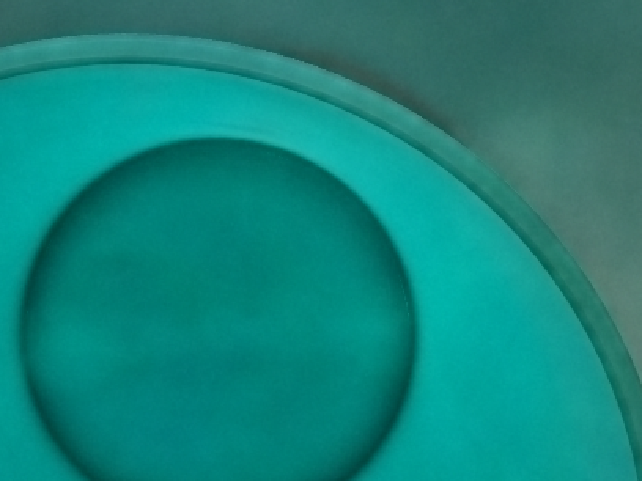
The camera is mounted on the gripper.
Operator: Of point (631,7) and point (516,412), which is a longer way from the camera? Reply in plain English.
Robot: That would be point (631,7).
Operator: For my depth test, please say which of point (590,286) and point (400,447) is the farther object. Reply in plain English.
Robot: I'd go with point (400,447).
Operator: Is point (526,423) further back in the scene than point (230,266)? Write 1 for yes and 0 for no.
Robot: 0
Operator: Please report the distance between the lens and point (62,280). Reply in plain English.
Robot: Estimated at 12.5 centimeters.
